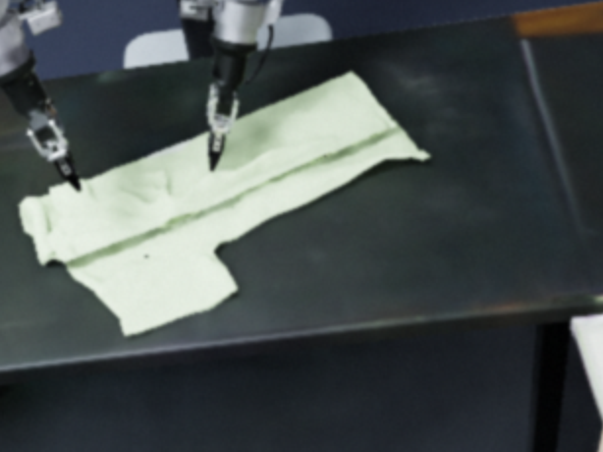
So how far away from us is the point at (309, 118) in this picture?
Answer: about 186 cm
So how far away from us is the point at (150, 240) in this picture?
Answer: about 174 cm
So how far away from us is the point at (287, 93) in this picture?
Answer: about 192 cm
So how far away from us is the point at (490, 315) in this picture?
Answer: about 161 cm
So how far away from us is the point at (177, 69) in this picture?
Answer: about 199 cm
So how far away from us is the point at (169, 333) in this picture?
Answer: about 164 cm
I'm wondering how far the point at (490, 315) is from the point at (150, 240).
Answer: about 49 cm
